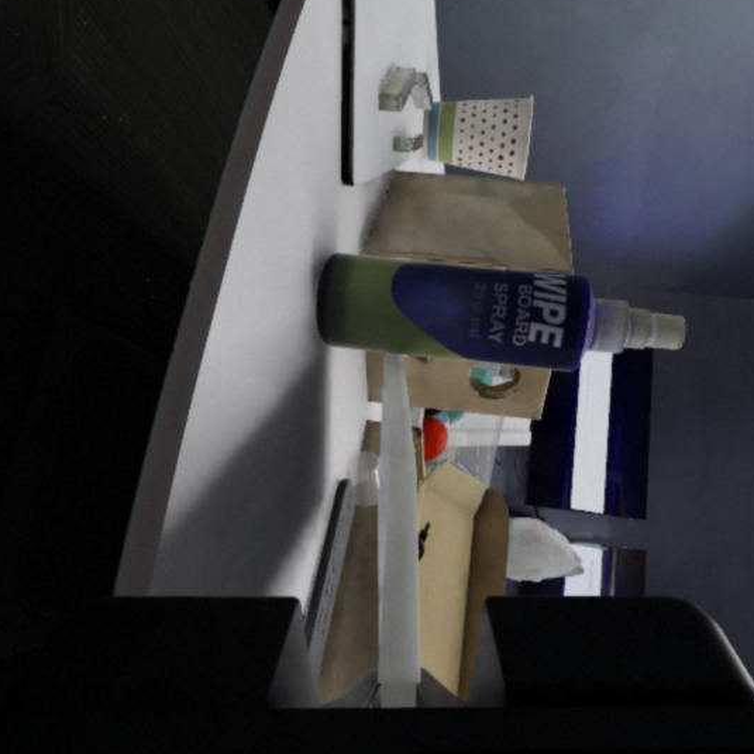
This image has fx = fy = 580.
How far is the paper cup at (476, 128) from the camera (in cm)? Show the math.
Physical span ≈ 7.0 cm
Edges: (472, 168), (479, 100)
Span in the image = √((479 - 472)² + (168 - 100)²) = 68 px
Depth = focal length · physical span / span in the image = 580 · 7.0 / 68 = 59.7 cm
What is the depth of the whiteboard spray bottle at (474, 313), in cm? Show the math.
Physical span ≈ 13.9 cm
Edges: (315, 299), (594, 325)
Span in the image = √((594 - 315)² + (325 - 299)²) = 280 px
Depth = focal length · physical span / span in the image = 580 · 13.9 / 280 = 28.8 cm
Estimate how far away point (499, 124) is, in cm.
61.5
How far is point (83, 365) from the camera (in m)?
1.268
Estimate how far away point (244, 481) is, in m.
0.228
